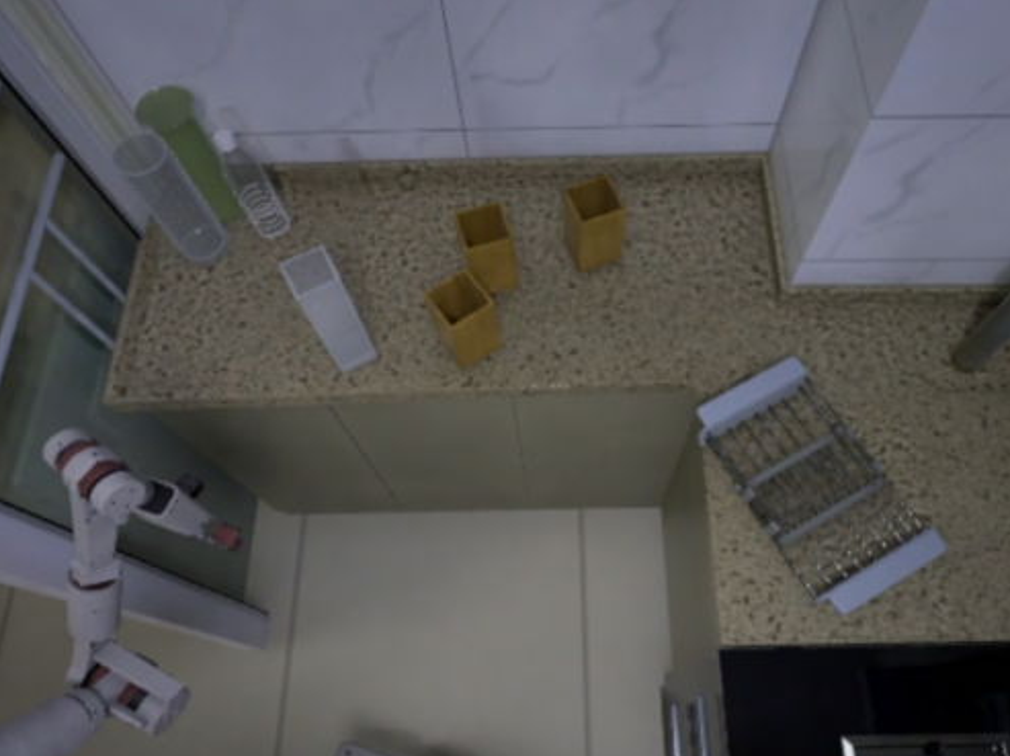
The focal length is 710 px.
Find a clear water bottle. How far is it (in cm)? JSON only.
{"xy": [240, 173], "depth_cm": 123.5}
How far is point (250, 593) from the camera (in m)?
1.979
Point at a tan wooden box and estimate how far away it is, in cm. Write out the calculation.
Pixel: (449, 310)
Opposite edges: (442, 282), (485, 354)
Span in the image = √((485 - 442)² + (354 - 282)²) = 84 px
True span ≈ 14.8 cm
Depth = focal length · true span / span in the image = 710 · 14.8 / 84 = 125.1 cm
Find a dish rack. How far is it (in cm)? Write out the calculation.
Pixel: (785, 380)
Opposite edges: (744, 383), (888, 587)
Span in the image = √((888 - 744)² + (587 - 383)²) = 250 px
True span ≈ 38.3 cm
Depth = focal length · true span / span in the image = 710 · 38.3 / 250 = 108.8 cm
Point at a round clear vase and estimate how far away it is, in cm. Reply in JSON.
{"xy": [175, 216], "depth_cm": 124.0}
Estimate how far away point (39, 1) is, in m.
1.092
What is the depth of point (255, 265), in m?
1.367
